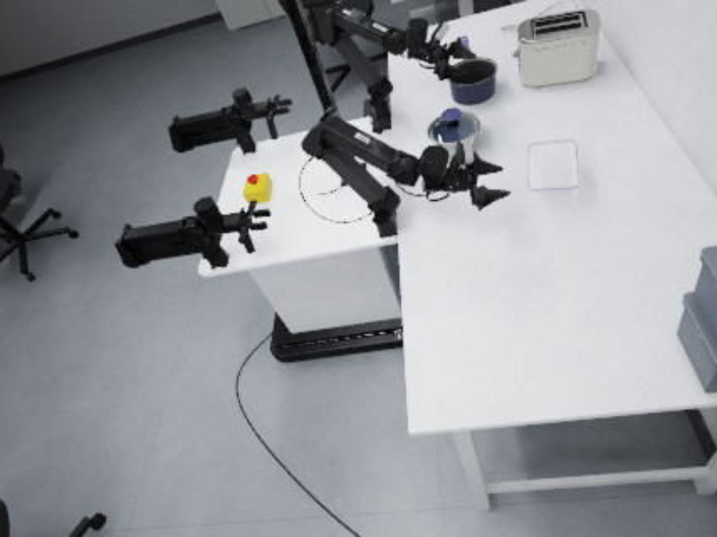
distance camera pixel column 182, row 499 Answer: 1.88m
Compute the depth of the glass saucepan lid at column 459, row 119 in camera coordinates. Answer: 1.53m
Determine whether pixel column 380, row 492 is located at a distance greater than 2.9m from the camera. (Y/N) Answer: N
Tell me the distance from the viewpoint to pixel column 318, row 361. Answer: 2.12m
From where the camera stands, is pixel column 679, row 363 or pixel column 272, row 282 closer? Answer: Pixel column 679, row 363
